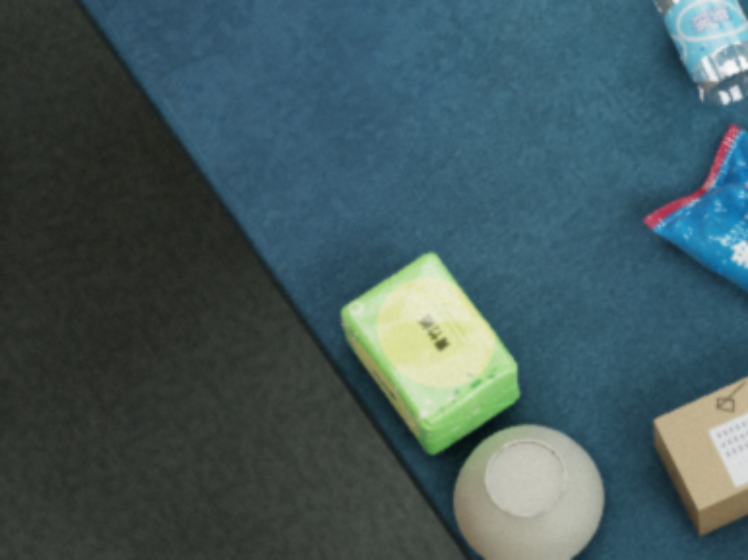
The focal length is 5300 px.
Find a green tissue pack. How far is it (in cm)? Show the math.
Pixel: (390, 332)
Edges: (382, 281), (481, 424)
Size in pixels = √((481 - 382)² + (424 - 281)²) = 174 px
Physical size ≈ 13.6 cm
Depth = focal length · physical size / size in pixels = 5300 · 13.6 / 174 = 414.3 cm
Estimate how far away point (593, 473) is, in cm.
411.3
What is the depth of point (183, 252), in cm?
499.1
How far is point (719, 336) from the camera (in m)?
4.188
